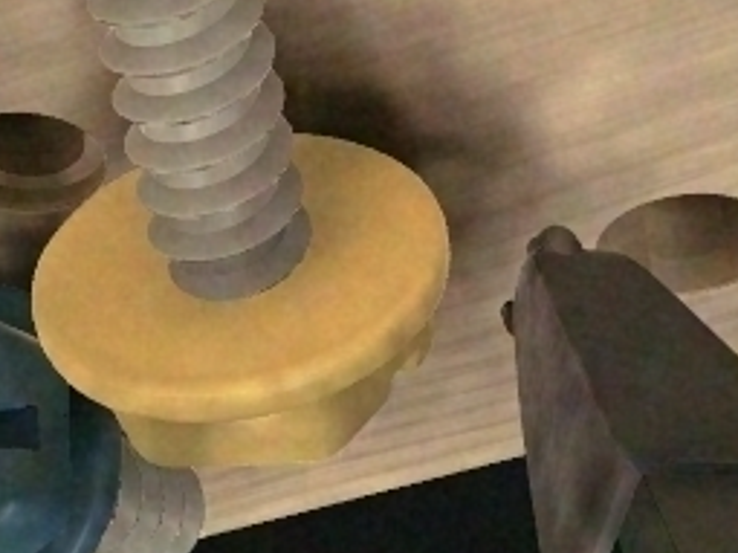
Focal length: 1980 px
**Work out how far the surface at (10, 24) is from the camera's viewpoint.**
Around 15.7 cm

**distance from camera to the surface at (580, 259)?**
Around 15.4 cm

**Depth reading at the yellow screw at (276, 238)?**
Around 15.2 cm

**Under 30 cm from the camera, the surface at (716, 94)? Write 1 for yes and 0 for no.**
1

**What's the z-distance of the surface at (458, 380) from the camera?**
Around 20.4 cm

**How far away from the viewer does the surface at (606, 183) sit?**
Around 17.7 cm

